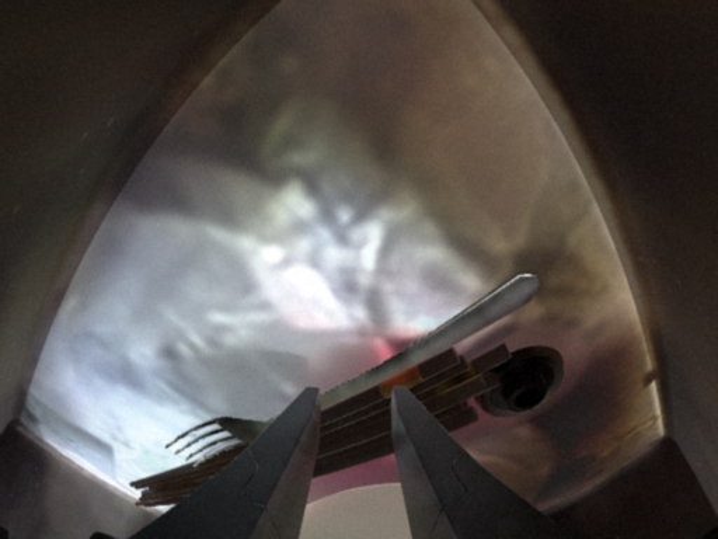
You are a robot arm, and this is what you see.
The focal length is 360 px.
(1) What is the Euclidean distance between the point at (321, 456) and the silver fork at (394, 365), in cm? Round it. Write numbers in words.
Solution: Six centimetres.
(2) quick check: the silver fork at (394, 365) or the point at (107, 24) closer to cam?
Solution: The point at (107, 24).
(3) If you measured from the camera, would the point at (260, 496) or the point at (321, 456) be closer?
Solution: The point at (260, 496).
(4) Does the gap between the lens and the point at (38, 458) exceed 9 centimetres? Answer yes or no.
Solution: Yes.
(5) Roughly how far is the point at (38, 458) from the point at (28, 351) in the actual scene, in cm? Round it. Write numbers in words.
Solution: Thirteen centimetres.
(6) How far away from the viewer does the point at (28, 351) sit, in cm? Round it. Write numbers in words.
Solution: Twelve centimetres.
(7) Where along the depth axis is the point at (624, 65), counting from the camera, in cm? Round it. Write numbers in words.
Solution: Five centimetres.
